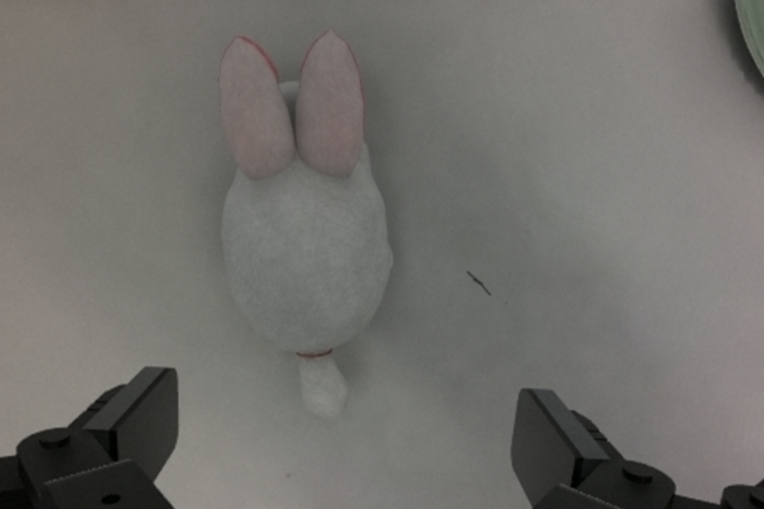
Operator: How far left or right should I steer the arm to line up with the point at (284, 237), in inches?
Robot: 1.1 inches to the left
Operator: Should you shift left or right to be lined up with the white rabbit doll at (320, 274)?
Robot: Left
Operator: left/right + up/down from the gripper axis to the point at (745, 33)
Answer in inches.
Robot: 7.3 inches to the right; 4.7 inches up
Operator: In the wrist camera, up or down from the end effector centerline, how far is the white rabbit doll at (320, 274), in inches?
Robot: 0.6 inches up
